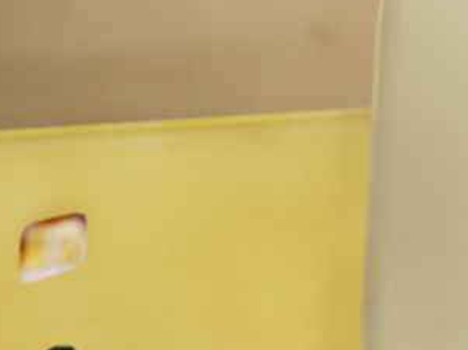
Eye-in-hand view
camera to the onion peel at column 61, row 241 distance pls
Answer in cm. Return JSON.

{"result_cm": 19.4}

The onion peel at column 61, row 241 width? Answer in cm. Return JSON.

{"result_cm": 1.6}

